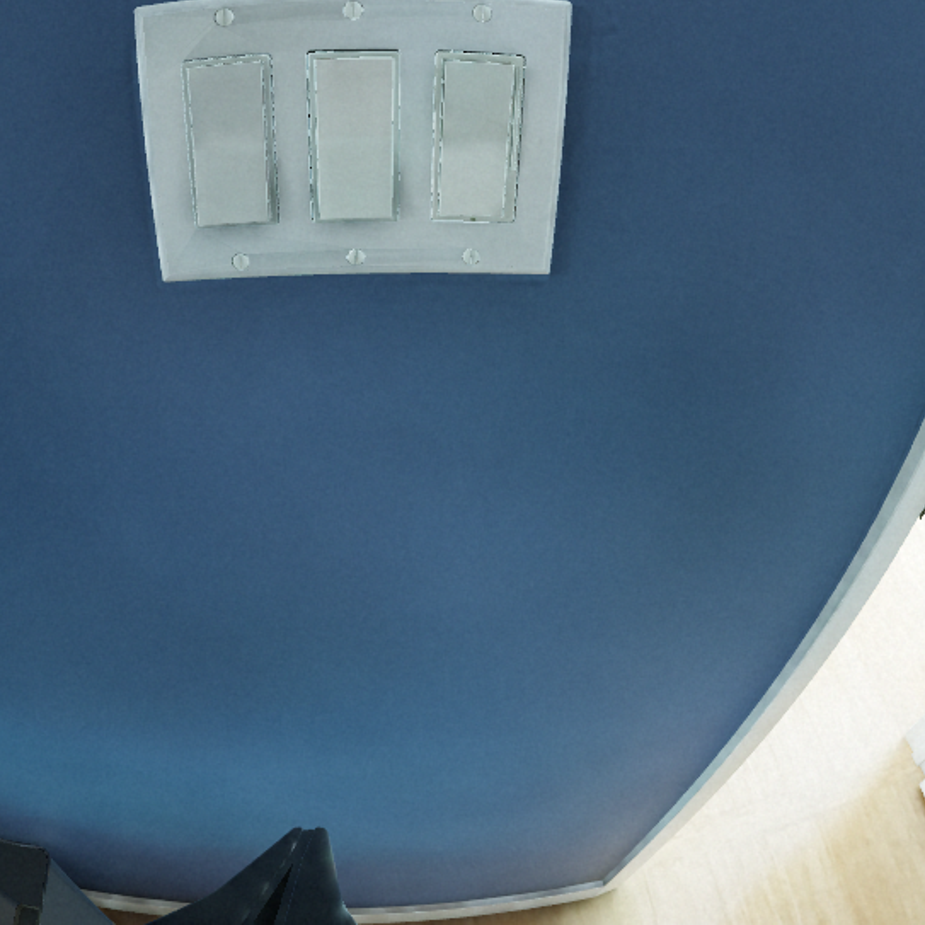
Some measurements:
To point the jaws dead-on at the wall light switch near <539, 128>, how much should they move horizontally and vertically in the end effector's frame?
right: 7.2cm, up: 13.0cm
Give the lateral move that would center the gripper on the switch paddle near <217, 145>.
left: 4.9cm
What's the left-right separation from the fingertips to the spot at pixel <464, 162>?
right: 4.3cm
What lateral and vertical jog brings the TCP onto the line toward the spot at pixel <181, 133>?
left: 6.3cm, up: 12.9cm
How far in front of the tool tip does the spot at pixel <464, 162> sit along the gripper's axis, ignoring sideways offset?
approximately 18.2cm
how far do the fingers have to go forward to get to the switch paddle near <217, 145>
approximately 17.5cm
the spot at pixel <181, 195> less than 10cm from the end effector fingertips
no
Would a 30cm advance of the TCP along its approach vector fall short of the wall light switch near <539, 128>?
no
